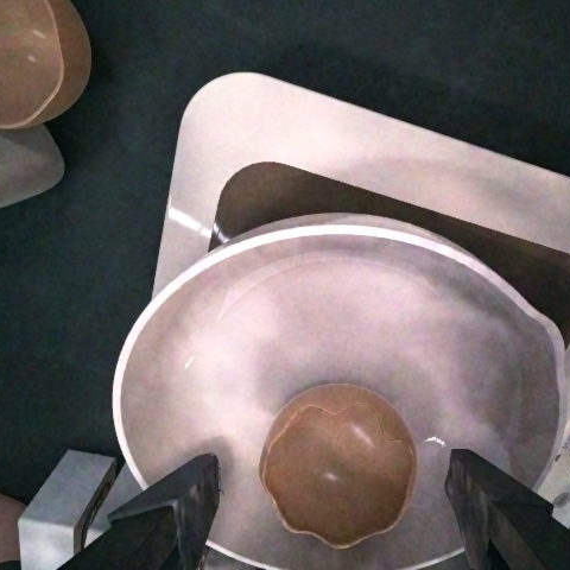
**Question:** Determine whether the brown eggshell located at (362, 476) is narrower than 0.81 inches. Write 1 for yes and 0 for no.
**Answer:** 0

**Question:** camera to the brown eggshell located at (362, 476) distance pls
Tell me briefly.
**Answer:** The brown eggshell located at (362, 476) is at a depth of 150 millimeters.

